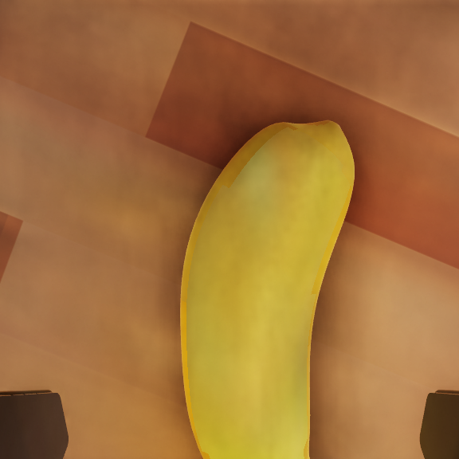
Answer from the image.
Seen from the hand camera, aiming at the surface at (249, 239) calls for a shift up.
Along the gripper's pointing direction, the surface at (249, 239) lies ahead of the fingertips by 2.8 cm.
The surface at (262, 63) is located 8.3 cm from the end effector's fingertips.
